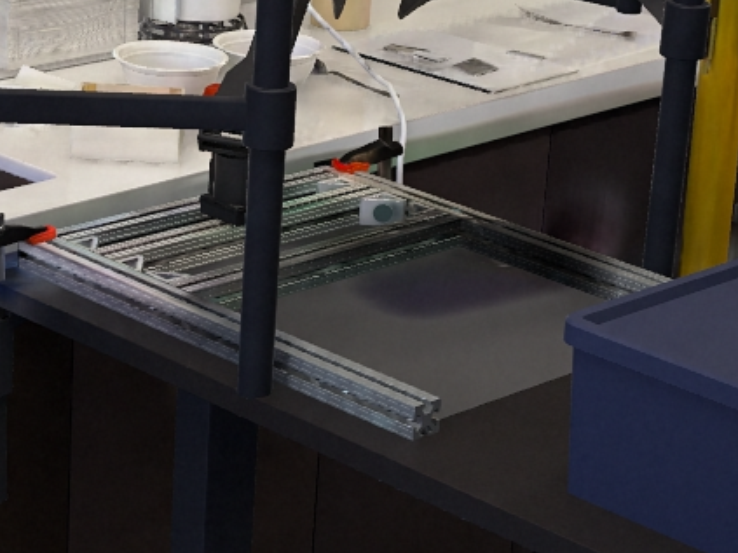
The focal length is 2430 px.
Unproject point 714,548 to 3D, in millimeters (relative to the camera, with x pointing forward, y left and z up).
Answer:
(2116, -300, -236)

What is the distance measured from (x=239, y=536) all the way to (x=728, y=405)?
102.4 cm

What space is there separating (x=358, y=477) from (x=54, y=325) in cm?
86.9

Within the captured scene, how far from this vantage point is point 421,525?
11.519 feet

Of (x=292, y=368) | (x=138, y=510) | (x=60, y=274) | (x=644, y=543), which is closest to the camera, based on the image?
(x=644, y=543)

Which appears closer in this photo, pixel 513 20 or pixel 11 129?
pixel 11 129

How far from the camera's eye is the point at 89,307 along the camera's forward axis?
8.510 feet

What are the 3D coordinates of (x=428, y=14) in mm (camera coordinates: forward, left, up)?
(3794, -92, 407)

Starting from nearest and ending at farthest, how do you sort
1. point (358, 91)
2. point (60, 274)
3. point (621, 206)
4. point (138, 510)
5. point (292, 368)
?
point (292, 368) < point (60, 274) < point (138, 510) < point (358, 91) < point (621, 206)

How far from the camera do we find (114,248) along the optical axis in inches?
105.05

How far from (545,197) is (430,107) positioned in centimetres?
31.3

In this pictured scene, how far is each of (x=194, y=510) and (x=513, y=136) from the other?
817mm

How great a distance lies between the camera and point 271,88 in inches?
89.93

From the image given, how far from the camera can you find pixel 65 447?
291.3cm

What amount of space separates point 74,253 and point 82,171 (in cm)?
27.9

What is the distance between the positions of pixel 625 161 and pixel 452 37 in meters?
0.32

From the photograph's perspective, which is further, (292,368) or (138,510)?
(138,510)

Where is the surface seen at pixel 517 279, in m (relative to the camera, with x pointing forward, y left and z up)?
(2.765, -0.168, -0.004)

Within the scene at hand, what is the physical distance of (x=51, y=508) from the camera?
292.3 centimetres

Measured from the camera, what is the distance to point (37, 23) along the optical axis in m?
3.33

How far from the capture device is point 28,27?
3.32 m

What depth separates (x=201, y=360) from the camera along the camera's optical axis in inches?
97.37

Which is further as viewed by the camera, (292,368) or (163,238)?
(163,238)
